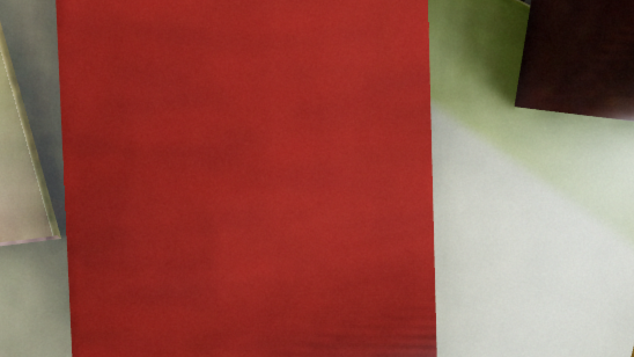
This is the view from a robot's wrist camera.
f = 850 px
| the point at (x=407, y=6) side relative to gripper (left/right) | right |
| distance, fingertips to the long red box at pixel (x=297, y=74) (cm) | 3.9 |
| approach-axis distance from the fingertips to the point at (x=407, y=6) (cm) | 4.0 |
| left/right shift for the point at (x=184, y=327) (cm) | left 1.4 |
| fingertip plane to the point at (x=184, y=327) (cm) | 1.8 |
